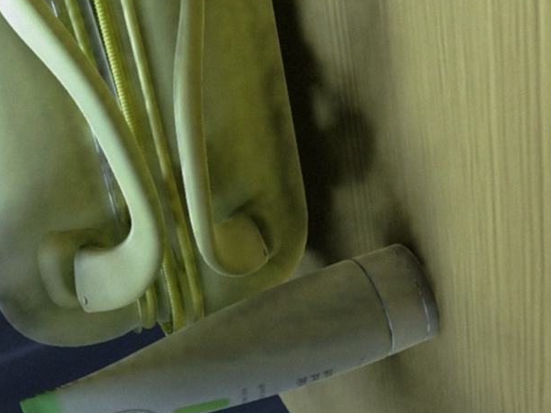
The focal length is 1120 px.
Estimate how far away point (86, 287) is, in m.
0.443
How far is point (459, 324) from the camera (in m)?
0.390
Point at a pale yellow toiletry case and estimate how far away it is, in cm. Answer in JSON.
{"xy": [148, 103], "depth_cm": 43.2}
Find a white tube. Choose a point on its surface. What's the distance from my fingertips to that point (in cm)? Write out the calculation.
Where the fingertips would meet: pixel (347, 234), depth ≈ 9.4 cm
White tube: pixel (304, 350), depth ≈ 39.5 cm
Forward = object depth - fingertip depth = 39.5 - 9.4 = 30.1 cm
Right of the fingertips ≈ 4.8 cm
Down from the fingertips ≈ 7.2 cm
Distance = √(forward² + right² + down²) = √(30.1² + 4.8² + 7.2²) = 31.3 cm
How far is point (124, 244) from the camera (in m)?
0.411
